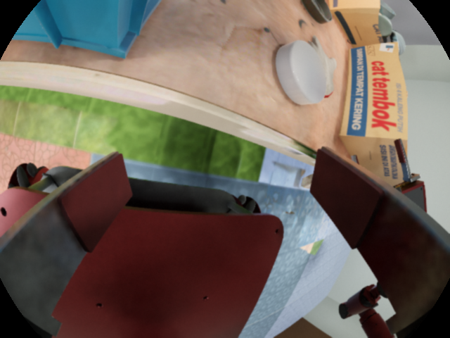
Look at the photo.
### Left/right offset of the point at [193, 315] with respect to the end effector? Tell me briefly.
Looks like 2.4 inches to the left.

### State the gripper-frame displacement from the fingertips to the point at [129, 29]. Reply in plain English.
3.5 inches to the left, 4.4 inches up and 3.4 inches forward, gripper frame.

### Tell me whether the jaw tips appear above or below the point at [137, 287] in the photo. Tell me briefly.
The jaw tips appear above the point at [137, 287] in the photo.

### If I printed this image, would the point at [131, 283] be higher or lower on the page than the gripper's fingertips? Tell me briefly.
In the image, the point at [131, 283] appears lower than the gripper's fingertips.

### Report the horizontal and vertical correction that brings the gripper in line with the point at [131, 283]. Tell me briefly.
About 5.3 inches to the left and 7.7 inches down.

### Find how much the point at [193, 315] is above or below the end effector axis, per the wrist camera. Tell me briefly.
Looks like 13.5 inches down.

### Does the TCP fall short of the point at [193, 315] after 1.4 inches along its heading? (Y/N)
Y

